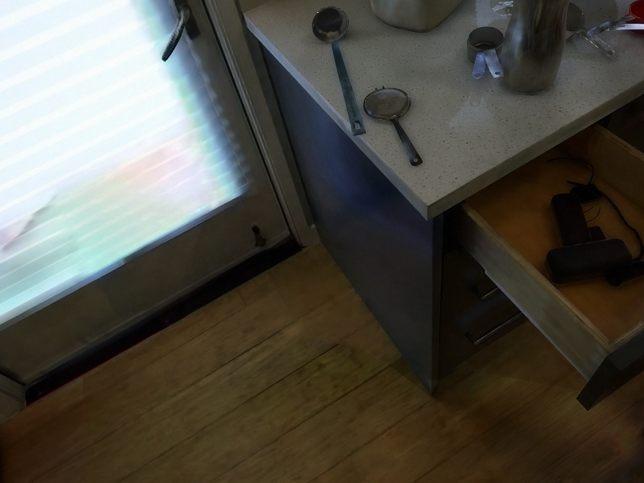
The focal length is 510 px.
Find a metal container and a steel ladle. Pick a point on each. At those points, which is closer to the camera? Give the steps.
Metal container: pixel (524, 50), depth ~ 71.6 cm
Steel ladle: pixel (322, 28), depth ~ 95.1 cm
Comparison: 71.6 < 95.1
Answer: metal container
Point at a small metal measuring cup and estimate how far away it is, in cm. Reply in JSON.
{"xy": [476, 41], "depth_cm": 84.9}
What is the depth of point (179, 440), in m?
1.455
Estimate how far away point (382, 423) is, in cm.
137.7
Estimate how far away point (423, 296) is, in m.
0.988
